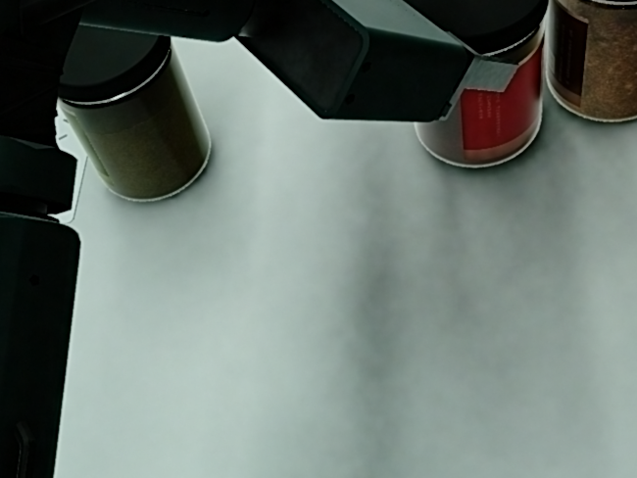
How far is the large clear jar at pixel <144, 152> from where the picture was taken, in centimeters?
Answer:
It's 59.9 cm away.
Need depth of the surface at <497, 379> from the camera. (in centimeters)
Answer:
Estimated at 53.2 cm.
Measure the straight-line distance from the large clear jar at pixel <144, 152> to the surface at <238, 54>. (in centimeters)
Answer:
Looks like 15.1 cm.
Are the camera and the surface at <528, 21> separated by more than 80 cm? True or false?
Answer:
False.
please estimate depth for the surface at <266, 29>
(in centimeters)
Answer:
Around 44.3 cm.
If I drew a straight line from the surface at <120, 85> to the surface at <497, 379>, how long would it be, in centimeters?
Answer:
Just about 27.5 cm.
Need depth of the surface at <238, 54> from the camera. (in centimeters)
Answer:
71.3 cm.
